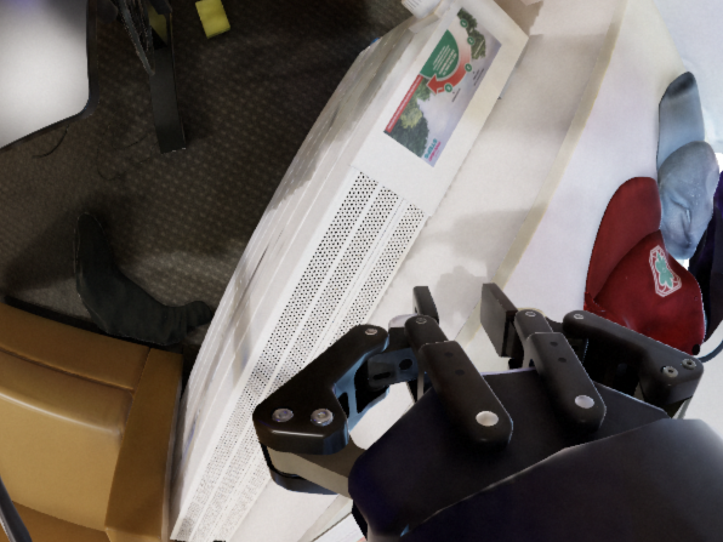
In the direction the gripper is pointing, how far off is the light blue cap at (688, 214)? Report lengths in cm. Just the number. 15.5
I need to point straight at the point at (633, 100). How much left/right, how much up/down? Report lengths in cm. right by 23.4, then up by 15.1
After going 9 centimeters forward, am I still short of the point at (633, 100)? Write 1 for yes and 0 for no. 1
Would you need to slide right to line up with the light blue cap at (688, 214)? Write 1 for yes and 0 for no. 1
